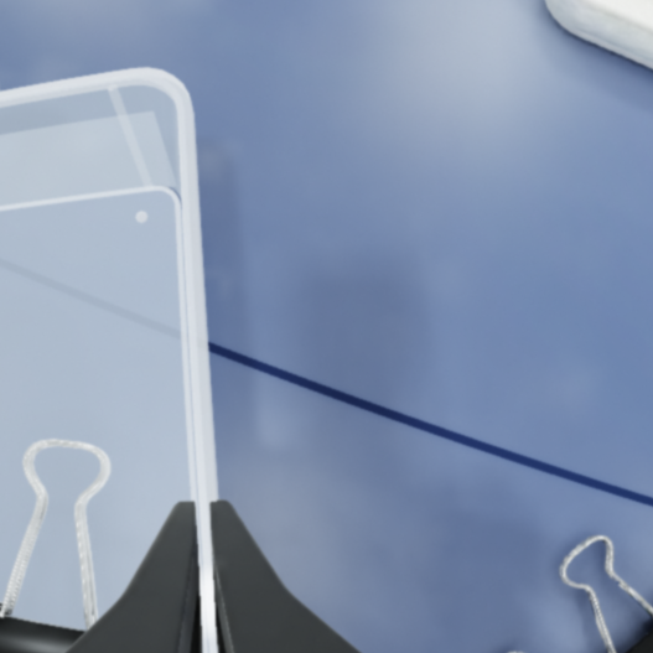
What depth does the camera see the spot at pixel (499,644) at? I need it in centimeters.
Seen from the camera, the spot at pixel (499,644) lies at a depth of 15.3 cm.
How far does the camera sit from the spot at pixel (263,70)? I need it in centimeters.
The distance between the lens and the spot at pixel (263,70) is 18.0 cm.
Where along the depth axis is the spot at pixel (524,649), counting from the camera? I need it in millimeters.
The z-distance from the camera to the spot at pixel (524,649) is 153 mm.
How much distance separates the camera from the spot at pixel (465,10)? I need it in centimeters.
The distance from the camera to the spot at pixel (465,10) is 18.8 cm.
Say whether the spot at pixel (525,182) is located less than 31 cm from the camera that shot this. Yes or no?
yes
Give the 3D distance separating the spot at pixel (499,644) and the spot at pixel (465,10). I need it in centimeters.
The segment joining the spot at pixel (499,644) and the spot at pixel (465,10) has a length of 18.2 cm.
